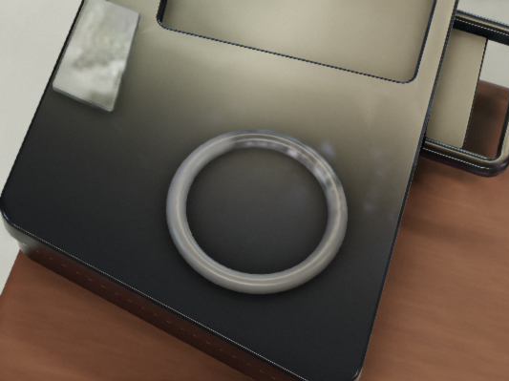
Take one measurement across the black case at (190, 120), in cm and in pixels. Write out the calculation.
Actual size: about 17.6 cm
Endpoints: (55, 64), (403, 210)
Size in pixels = sqrt((403 - 55)^2 + (210 - 64)^2) = 377 px
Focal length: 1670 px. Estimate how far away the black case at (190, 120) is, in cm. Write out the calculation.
Depth = focal length * actual size / size in pixels = 1670 * 17.6 / 377 = 78.0 cm
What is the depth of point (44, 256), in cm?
76.9
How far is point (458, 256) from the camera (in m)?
0.803
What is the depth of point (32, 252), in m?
0.772
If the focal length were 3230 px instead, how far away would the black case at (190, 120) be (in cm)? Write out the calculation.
Depth = focal length * actual size / size in pixels = 3230 * 17.6 / 377 = 150.8 cm
